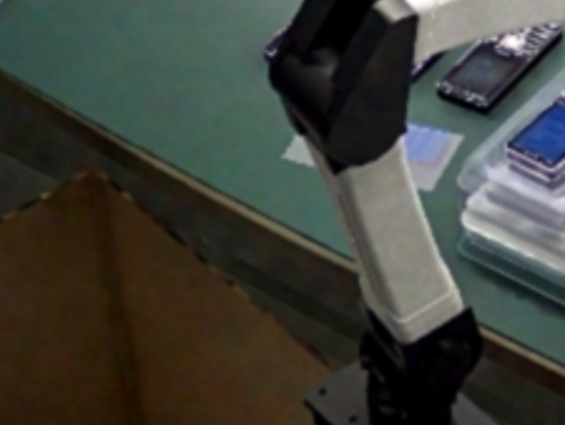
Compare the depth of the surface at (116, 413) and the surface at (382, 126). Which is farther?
The surface at (116, 413)
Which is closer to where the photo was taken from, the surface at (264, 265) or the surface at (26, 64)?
The surface at (26, 64)
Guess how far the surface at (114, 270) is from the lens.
4.59 m
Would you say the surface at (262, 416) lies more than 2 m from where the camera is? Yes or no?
Yes
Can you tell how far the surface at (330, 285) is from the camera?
5.04 m
